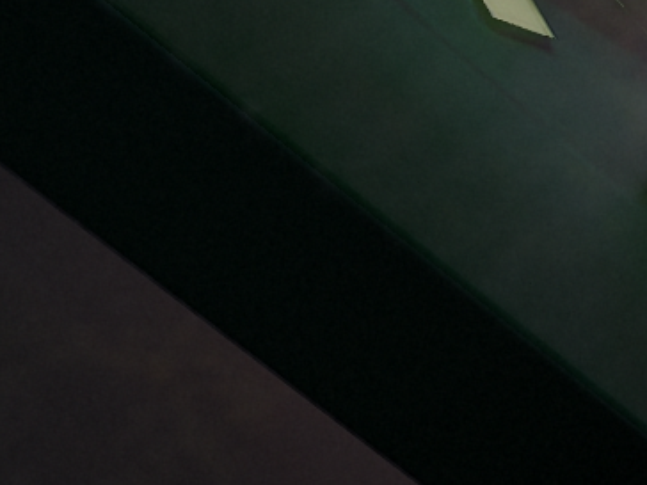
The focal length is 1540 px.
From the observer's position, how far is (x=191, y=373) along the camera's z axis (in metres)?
1.335

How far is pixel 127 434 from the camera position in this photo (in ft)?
4.074

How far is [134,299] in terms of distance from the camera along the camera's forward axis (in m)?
1.355

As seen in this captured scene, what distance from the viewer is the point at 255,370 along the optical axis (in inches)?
54.73

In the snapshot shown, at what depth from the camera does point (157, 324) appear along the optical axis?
1.352m

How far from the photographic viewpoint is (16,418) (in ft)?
3.884

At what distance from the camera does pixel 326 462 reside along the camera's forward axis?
1365 mm

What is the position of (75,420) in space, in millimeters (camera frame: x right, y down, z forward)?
(-193, 139, 1219)

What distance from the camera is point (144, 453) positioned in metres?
1.239

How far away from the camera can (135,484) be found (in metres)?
1.212
